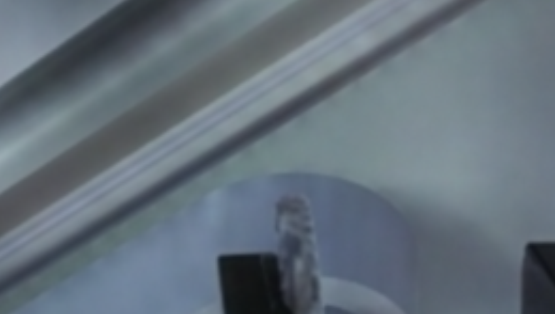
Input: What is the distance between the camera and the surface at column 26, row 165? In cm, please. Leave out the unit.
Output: 26.1
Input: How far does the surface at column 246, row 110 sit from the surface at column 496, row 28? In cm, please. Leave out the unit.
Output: 4.6
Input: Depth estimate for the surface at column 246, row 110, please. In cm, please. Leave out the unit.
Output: 25.5
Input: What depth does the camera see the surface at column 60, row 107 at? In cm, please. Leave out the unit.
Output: 25.3
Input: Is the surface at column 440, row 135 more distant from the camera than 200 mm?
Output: yes
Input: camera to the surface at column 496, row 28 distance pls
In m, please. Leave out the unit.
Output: 0.254
